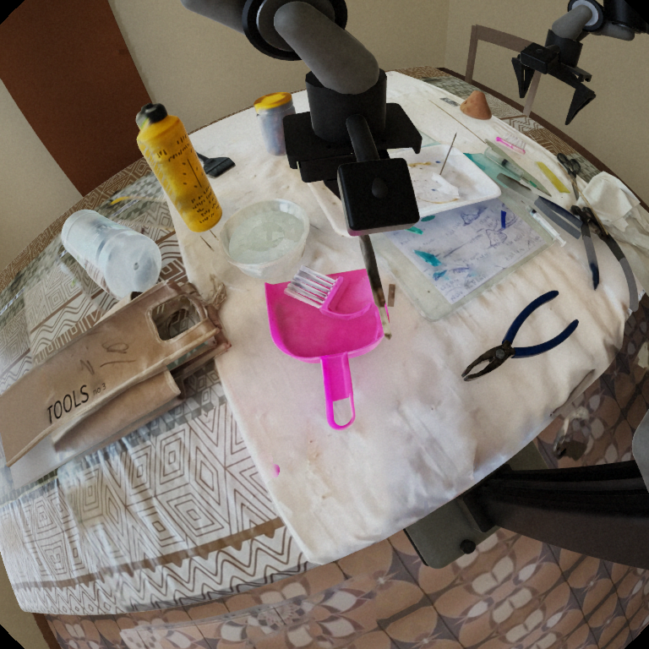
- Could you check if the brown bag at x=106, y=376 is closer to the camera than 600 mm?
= yes
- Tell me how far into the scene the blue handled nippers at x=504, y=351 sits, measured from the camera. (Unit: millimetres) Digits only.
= 287
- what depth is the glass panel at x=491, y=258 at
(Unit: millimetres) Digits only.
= 351
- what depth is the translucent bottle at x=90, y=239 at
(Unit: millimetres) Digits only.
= 339
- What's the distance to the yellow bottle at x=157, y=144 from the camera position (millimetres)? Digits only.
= 279
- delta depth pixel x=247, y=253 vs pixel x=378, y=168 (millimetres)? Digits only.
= 205
